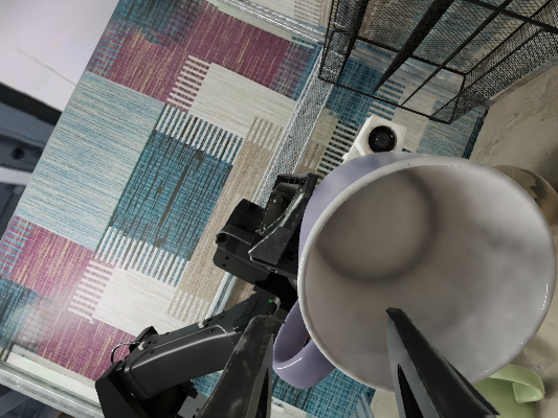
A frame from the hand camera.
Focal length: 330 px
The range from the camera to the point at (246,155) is 31.6 in.
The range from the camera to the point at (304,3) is 28.1 in.
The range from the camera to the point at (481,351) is 4.7 in.
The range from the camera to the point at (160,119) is 32.2 in.
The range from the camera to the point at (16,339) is 31.8 in.
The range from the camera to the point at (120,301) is 31.4 in.
